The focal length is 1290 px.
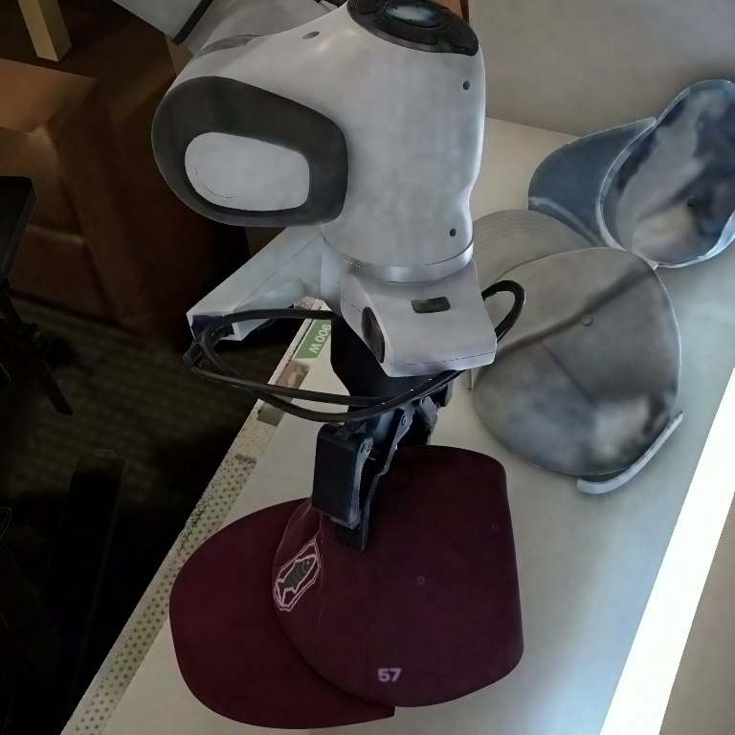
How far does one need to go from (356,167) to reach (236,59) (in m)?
0.085

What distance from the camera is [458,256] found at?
28.62 inches

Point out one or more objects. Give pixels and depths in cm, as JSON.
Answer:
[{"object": "maroon cap", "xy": [271, 635], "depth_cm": 89.8}]

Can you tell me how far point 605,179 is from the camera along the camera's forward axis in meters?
1.217

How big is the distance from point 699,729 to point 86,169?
182.5cm

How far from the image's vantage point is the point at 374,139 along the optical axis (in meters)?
0.673

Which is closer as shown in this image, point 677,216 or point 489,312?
point 489,312

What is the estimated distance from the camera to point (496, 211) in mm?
1209

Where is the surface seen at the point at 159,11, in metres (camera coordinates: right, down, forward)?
(-0.125, -0.214, 0.778)

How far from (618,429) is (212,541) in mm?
349

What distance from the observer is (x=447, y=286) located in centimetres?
72.6

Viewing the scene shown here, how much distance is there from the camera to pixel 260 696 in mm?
879

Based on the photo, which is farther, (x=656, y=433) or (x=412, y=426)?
(x=656, y=433)

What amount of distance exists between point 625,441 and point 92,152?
122.5 centimetres

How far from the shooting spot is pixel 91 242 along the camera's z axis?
2102 mm

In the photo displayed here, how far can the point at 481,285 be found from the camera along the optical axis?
1.159 m

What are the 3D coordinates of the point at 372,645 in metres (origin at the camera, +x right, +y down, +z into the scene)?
(0.003, 0.182, 0.847)

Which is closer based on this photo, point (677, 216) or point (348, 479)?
point (348, 479)
